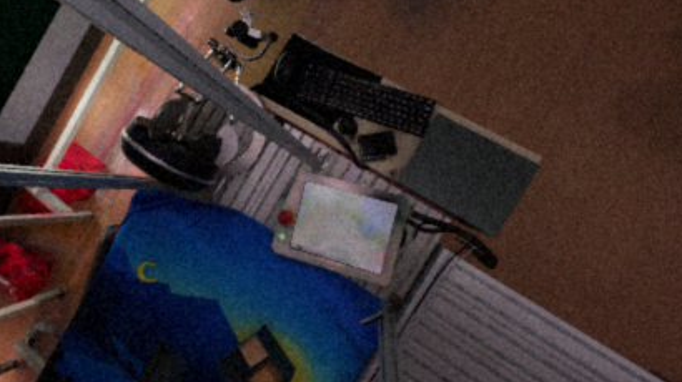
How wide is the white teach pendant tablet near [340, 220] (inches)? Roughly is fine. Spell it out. thirteen inches
